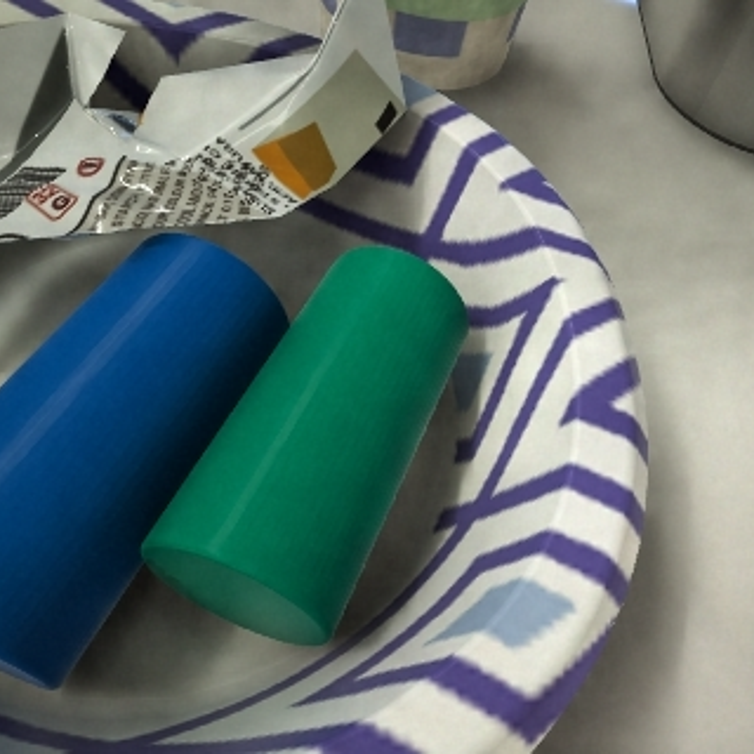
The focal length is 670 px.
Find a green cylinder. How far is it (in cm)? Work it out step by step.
Pixel: (359, 397)
Edges: (219, 617), (445, 278)
Apparent size = √((445 - 219)² + (617 - 278)²) = 407 px
Real size ≈ 6.3 cm
Distance from the camera = focal length · real size / apparent size = 670 · 6.3 / 407 = 10.4 cm
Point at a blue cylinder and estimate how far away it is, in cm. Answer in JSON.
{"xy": [41, 580], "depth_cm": 7.7}
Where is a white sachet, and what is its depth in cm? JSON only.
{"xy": [269, 149], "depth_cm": 11.5}
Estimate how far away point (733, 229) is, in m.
0.187
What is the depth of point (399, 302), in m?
0.108
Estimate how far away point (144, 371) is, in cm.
9.2
